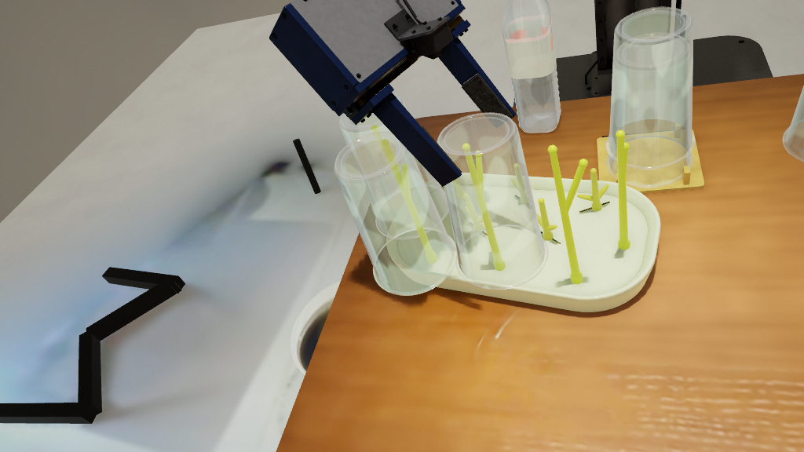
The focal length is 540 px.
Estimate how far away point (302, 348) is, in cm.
109.7
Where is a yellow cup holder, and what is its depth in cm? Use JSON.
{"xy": [695, 175], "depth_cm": 61.6}
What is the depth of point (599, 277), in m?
0.534
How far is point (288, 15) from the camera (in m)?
0.396
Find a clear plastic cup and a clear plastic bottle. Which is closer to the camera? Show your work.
Clear plastic cup: at (509, 216), depth ≈ 47.8 cm
Clear plastic bottle: at (529, 96), depth ≈ 71.4 cm
Compare the depths: 47.8 < 71.4
Closer to the camera: clear plastic cup
